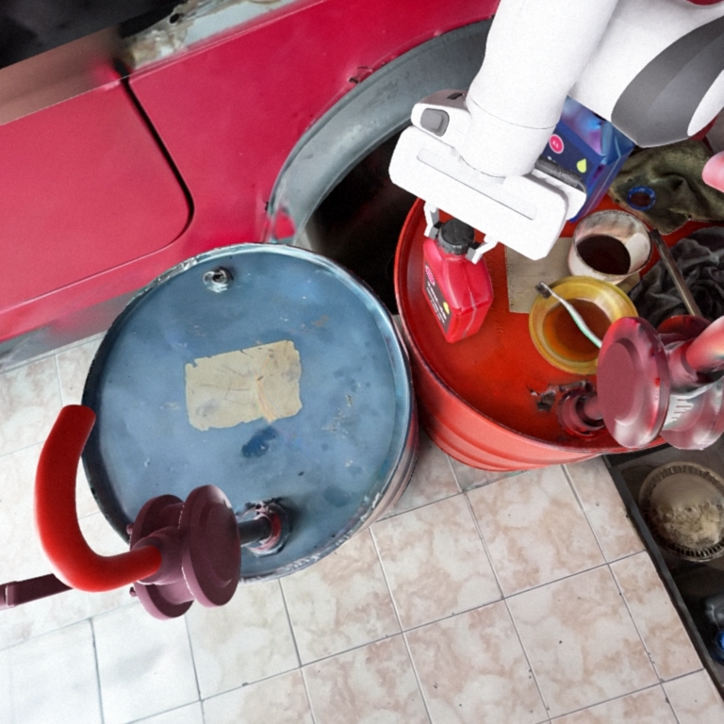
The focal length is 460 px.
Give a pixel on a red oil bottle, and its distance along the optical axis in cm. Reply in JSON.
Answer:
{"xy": [466, 292], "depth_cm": 58.3}

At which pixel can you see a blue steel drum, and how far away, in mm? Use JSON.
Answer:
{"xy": [238, 480], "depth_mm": 746}

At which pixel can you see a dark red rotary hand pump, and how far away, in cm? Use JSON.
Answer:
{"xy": [666, 366], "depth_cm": 41.0}

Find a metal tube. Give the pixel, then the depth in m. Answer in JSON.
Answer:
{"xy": [682, 290], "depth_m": 0.682}

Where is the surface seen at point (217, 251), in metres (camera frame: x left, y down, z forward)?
(0.263, -0.202, 0.838)

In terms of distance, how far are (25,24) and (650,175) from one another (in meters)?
1.25

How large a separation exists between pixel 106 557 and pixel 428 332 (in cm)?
53.8

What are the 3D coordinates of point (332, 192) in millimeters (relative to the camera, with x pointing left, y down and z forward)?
(70, -399, 1086)

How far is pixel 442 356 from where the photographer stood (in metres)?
0.74

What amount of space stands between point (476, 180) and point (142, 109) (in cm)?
54.8

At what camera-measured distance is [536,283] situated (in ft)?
2.45

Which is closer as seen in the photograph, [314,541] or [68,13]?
[314,541]

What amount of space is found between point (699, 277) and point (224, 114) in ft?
2.62

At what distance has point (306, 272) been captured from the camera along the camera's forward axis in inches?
32.58

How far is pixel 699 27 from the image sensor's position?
353 millimetres

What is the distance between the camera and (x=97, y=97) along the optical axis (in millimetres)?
671

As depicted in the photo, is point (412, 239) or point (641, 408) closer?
point (641, 408)

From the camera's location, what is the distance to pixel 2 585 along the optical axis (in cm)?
36.4

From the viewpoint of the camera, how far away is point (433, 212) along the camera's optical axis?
21.41 inches

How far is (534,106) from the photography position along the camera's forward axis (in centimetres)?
39.5

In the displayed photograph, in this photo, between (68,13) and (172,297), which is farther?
(68,13)
